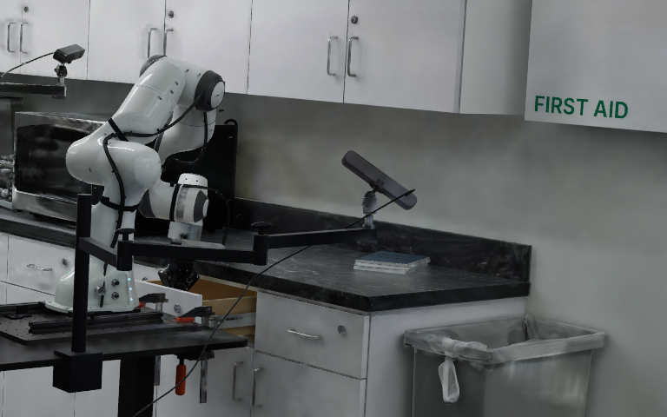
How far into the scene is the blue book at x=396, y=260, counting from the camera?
It's 4.33 meters away.
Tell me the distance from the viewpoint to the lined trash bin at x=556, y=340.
Somewhere near 3.89 meters.
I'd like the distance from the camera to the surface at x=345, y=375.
Depth: 3.90 meters.
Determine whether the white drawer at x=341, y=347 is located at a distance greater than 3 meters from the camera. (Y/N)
Y
